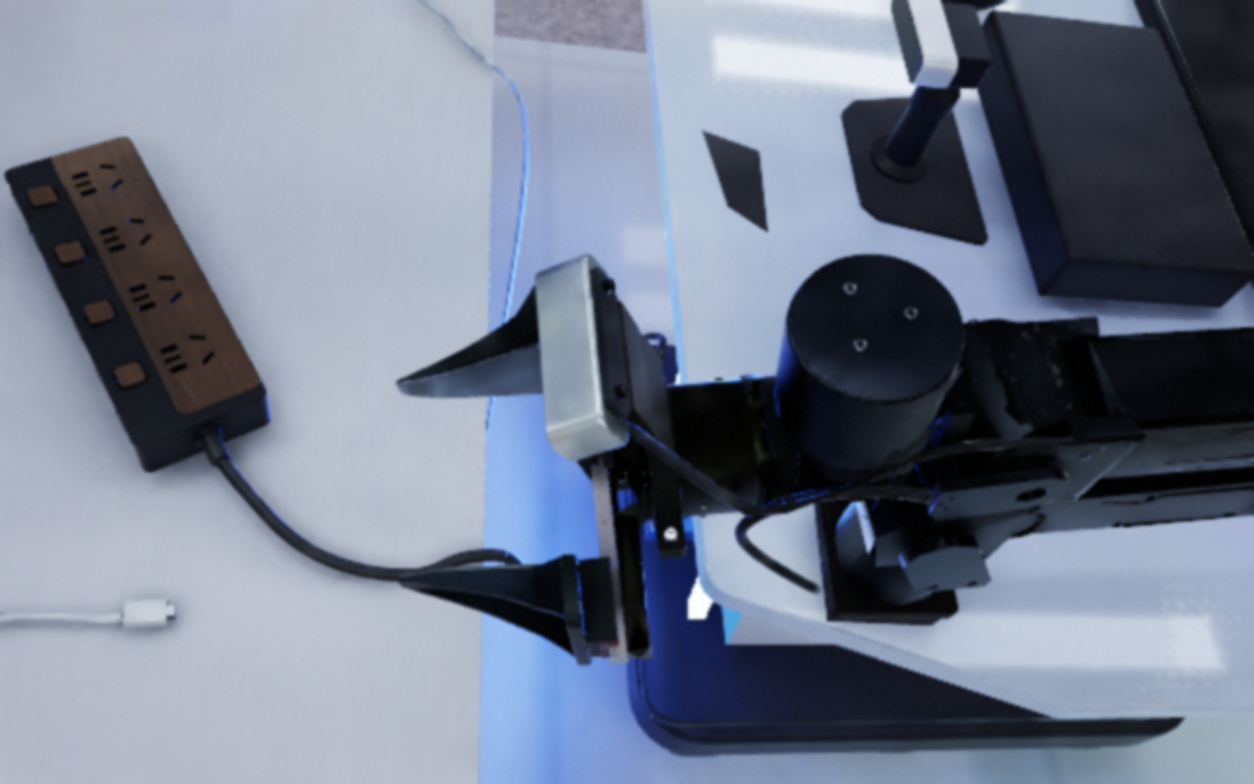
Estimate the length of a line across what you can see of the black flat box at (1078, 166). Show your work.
Actual size ~ 14.9 cm
Edge pixels: (1007, 188), (1200, 130)
Size in the image = sqrt((1200 - 1007)**2 + (188 - 130)**2) = 202 px
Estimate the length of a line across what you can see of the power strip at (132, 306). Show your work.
Actual size ~ 6.9 cm
Edge pixels: (78, 333), (203, 273)
Size in the image = sqrt((203 - 78)**2 + (333 - 273)**2) = 139 px
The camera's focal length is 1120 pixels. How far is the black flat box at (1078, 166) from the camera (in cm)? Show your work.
Distance = focal length * actual size / size in the image = 1120 * 14.9 / 202 = 82.6 cm
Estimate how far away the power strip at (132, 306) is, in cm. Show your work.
Distance = focal length * actual size / size in the image = 1120 * 6.9 / 139 = 55.6 cm
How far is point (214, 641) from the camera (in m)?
0.53
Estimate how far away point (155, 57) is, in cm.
70.7
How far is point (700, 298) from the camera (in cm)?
69.4
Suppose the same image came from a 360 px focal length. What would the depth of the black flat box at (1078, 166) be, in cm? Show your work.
Distance = focal length * actual size / size in the image = 360 * 14.9 / 202 = 26.6 cm
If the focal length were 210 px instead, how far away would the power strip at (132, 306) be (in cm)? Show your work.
Distance = focal length * actual size / size in the image = 210 * 6.9 / 139 = 10.4 cm
